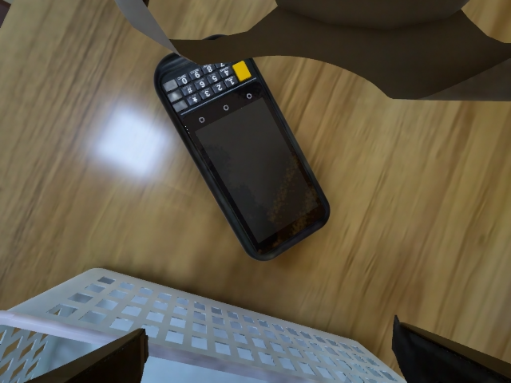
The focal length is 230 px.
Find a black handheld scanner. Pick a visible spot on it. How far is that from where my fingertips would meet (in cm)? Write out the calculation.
Where the fingertips would meet: pixel (272, 340), depth ≈ 8.6 cm
Black handheld scanner: pixel (247, 163), depth ≈ 15.4 cm
Forward = object depth - fingertip depth = 15.4 - 8.6 = 6.8 cm
Right of the fingertips ≈ -1.1 cm
Down from the fingertips ≈ -7.6 cm
Total distance = sqrt(forward^2 + right^2 + down^2) = sqrt(6.8^2 + (-1.1)^2 + (-7.6)^2) = 10.3 cm
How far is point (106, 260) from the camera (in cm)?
16.6
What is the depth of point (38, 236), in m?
0.156
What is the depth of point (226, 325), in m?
0.146
